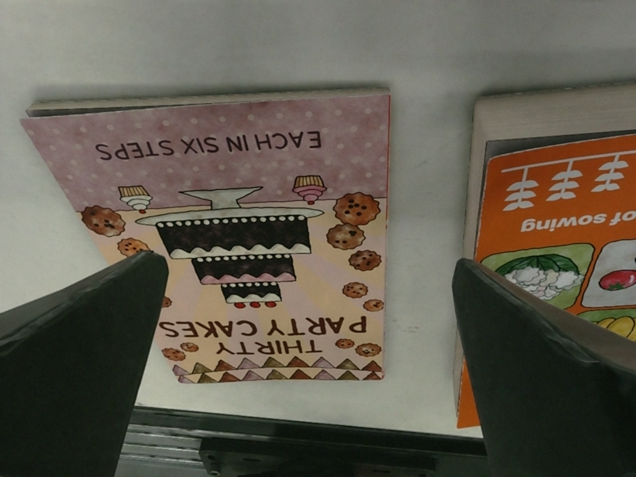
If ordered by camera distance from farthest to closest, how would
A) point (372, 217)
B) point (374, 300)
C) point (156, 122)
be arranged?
point (374, 300), point (372, 217), point (156, 122)

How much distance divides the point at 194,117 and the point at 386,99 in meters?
0.067

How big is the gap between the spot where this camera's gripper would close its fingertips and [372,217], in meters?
0.066

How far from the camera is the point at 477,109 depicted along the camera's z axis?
0.160 metres

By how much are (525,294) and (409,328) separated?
0.163m

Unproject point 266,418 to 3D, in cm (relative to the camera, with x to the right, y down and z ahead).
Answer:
(-4.3, 15.0, 40.8)

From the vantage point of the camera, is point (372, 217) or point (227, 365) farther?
point (227, 365)

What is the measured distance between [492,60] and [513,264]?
0.073m

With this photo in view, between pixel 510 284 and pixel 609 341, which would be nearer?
pixel 609 341

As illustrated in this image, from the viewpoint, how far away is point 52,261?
0.253m

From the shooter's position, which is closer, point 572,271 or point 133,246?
point 572,271

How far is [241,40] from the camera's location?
15.8cm

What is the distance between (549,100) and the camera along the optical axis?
15.6 centimetres

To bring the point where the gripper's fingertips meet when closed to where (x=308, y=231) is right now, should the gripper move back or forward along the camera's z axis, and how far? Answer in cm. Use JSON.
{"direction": "forward", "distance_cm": 6.7}

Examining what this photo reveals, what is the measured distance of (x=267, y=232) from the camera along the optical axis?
21.2 cm

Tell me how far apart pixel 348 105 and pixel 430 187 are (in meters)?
0.053

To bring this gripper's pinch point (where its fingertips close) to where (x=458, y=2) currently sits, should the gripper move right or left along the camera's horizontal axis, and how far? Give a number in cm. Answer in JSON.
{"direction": "right", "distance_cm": 4.5}

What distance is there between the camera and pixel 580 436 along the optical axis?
0.080m

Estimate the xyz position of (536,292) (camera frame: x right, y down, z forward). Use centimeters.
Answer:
(8.6, 2.2, 19.4)

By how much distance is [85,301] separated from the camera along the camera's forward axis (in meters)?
0.106

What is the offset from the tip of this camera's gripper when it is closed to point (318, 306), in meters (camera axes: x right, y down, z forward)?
(0.004, 0.033, 0.107)

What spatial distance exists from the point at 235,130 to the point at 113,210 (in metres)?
0.068

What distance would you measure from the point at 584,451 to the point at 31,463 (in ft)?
0.314

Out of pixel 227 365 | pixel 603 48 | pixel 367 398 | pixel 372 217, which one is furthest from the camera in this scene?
pixel 367 398

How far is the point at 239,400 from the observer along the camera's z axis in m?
0.357

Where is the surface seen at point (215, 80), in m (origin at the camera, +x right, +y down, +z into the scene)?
(-0.036, -0.055, 0.169)

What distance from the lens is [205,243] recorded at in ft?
0.716
